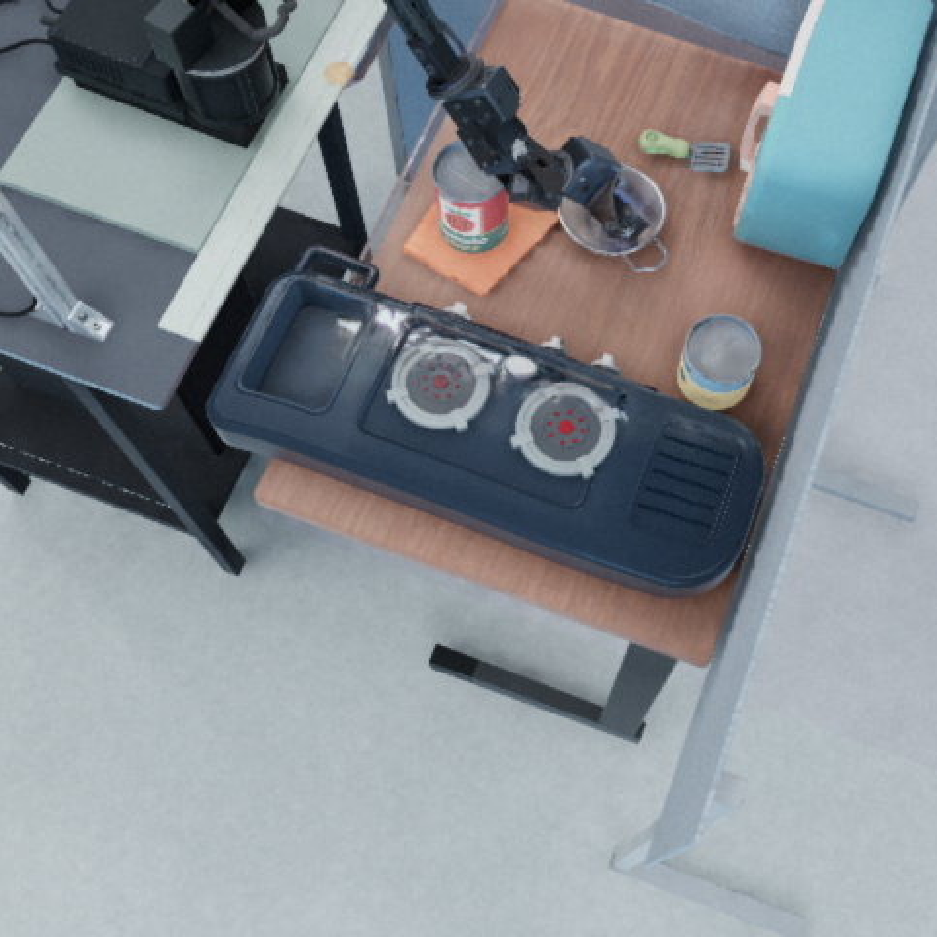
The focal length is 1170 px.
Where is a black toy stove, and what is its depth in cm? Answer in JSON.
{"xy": [448, 412], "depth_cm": 95.9}
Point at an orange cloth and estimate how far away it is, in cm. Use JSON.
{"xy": [432, 250], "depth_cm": 105.7}
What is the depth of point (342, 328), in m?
1.02
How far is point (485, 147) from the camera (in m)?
0.90
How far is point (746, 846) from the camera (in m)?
1.54
